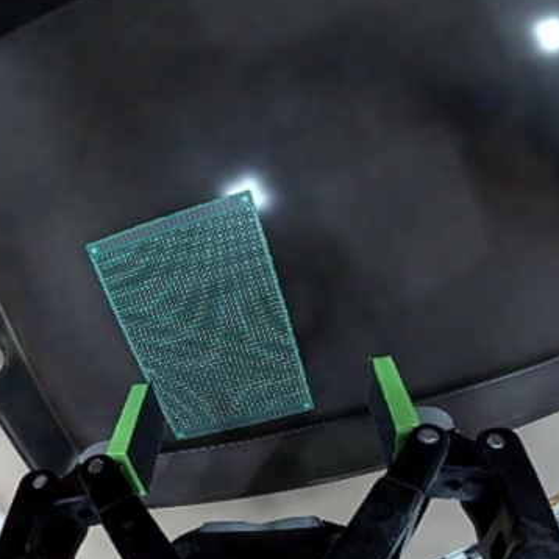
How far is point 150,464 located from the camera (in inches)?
4.97

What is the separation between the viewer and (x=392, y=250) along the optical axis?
0.187 metres

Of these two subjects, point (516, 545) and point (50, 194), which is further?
point (50, 194)

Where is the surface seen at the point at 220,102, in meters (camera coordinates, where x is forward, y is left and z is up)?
(0.159, 0.024, 0.075)

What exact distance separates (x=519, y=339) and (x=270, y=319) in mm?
149

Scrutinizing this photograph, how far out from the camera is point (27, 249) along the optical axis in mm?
172

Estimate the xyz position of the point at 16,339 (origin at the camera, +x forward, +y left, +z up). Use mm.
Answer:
(187, 144, -31)

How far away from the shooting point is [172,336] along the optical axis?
0.191 metres

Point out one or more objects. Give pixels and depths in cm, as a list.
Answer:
- green circuit board [202, 300]: 18.6 cm

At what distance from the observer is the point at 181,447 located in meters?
0.218

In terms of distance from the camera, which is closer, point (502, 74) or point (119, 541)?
point (119, 541)

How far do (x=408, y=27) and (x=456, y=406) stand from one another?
0.200 meters

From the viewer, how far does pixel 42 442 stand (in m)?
0.196

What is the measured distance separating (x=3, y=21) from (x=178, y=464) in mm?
254

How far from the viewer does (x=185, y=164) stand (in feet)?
0.548

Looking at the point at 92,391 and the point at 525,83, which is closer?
the point at 525,83

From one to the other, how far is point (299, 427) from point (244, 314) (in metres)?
0.077

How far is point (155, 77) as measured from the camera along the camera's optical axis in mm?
153
